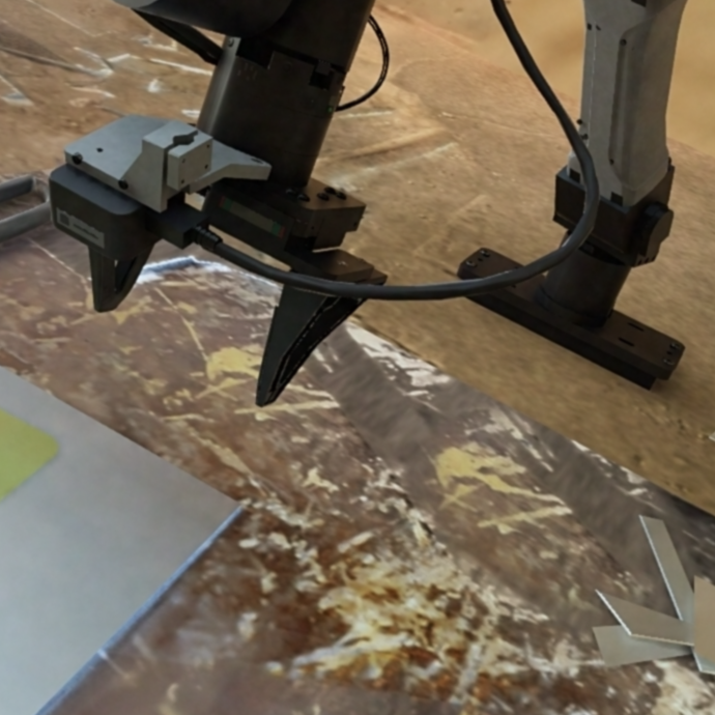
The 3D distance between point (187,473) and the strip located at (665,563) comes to 295mm.
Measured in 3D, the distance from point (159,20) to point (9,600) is 262mm.
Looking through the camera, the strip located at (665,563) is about 626mm away.
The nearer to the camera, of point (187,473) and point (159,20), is point (159,20).
